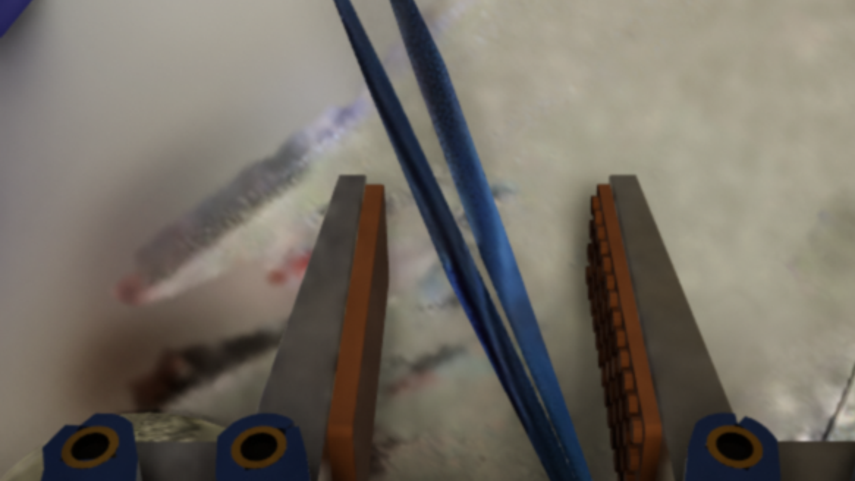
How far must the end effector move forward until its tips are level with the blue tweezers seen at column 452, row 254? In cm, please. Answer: 1.5 centimetres
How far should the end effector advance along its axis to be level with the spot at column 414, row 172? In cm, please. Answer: 2.2 centimetres
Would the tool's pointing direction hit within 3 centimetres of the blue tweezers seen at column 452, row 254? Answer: yes
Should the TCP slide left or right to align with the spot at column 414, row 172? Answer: left
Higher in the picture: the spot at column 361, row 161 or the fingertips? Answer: the spot at column 361, row 161
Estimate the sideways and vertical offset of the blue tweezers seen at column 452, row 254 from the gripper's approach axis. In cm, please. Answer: 0.6 centimetres left, then 1.6 centimetres down
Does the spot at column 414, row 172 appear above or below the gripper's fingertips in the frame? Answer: above
